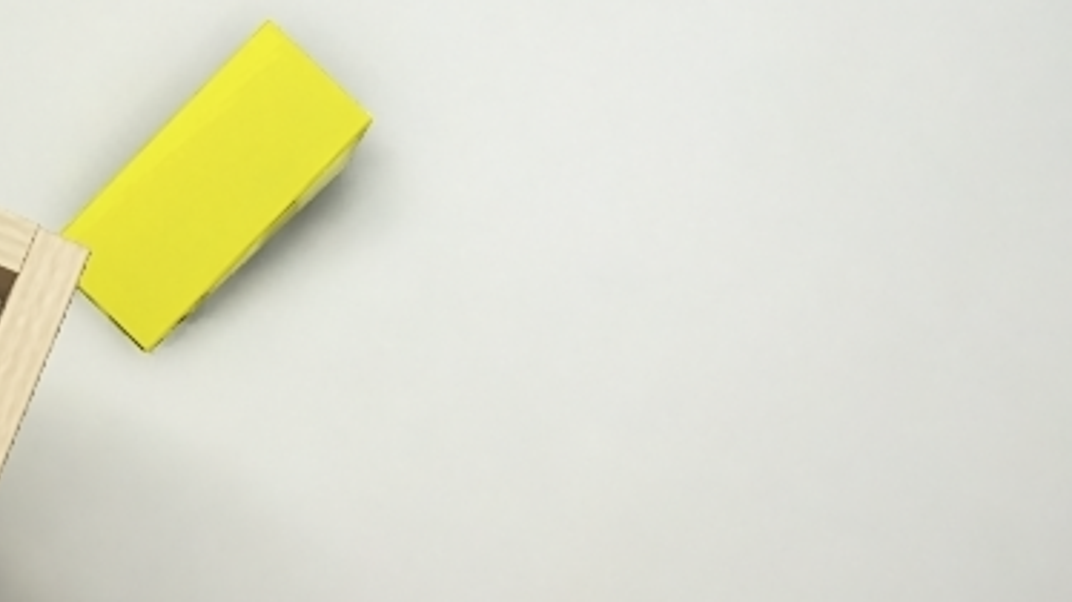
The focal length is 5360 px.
Operator: Say the depth of the yellow block at pixel (x=202, y=167). (in inches)
Robot: around 41.2 in
Operator: longest dimension the yellow block at pixel (x=202, y=167)
(in inches)
Robot: around 2.5 in
Operator: Can the hand, opened 2 in, get around the yellow block at pixel (x=202, y=167)? Yes or no?
Robot: yes
